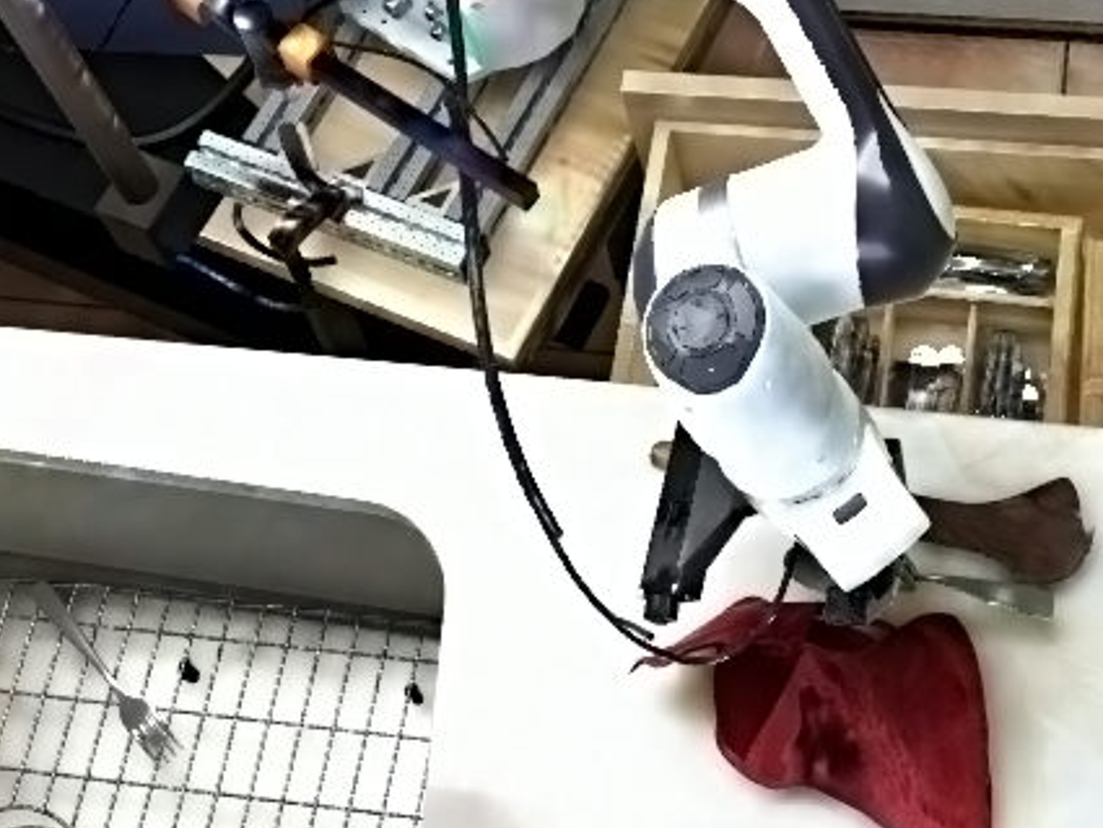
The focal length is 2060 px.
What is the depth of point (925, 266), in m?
1.14
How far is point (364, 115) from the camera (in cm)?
185.3
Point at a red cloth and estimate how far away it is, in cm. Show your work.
Location: (904, 738)
Endpoints: (716, 746), (988, 746)
Size in pixels = 988 - 716 = 272 px
Actual size ≈ 17.7 cm
Depth = focal length * actual size / size in pixels = 2060 * 17.7 / 272 = 134.1 cm
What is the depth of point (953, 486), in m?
1.42
